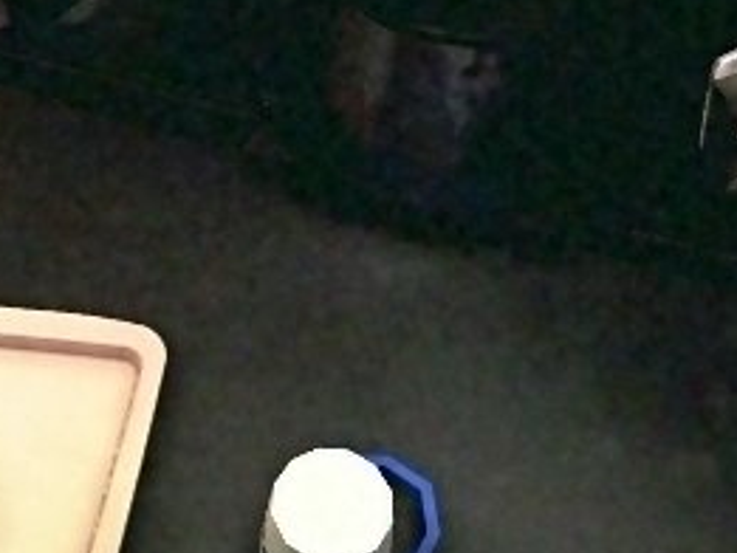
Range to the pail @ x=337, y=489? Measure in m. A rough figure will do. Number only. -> 0.22
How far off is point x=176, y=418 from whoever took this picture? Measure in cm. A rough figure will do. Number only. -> 28
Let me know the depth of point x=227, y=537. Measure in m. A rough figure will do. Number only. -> 0.25
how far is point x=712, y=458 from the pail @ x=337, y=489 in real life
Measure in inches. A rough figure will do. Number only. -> 7
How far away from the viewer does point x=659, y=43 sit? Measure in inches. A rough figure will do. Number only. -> 21
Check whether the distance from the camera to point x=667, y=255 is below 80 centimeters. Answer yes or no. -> yes
